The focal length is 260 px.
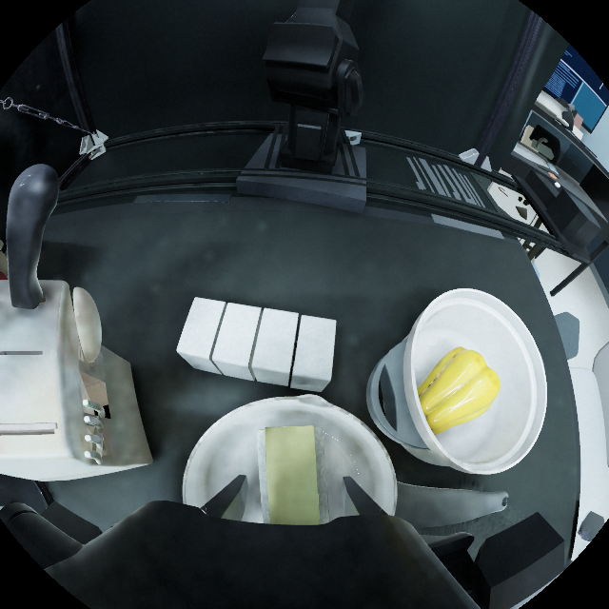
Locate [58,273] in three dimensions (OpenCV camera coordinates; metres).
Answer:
(-0.275, -0.035, 0.191)

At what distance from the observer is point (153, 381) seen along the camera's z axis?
0.16m

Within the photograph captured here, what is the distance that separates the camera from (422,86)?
287 mm

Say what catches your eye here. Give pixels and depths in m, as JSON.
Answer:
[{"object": "grey handled knife", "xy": [39, 199], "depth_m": 0.038}, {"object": "white block", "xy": [270, 345], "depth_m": 0.140}]

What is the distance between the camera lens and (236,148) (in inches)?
12.68

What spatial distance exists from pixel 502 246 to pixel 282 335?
1.062ft

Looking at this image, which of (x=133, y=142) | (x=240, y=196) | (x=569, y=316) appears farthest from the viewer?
(x=569, y=316)

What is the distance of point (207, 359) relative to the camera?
0.439 feet

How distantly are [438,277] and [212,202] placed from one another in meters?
0.25

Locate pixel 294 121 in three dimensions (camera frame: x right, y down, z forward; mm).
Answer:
(-10, -186, 214)

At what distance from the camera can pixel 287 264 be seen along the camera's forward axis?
217 mm

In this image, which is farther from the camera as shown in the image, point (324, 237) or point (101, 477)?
point (324, 237)

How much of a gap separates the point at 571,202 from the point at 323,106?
1.517 ft

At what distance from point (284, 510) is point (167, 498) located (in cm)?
8.6

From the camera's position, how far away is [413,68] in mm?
262

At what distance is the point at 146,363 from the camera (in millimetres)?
162

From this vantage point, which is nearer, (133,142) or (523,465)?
(523,465)

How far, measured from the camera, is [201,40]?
21.6 centimetres
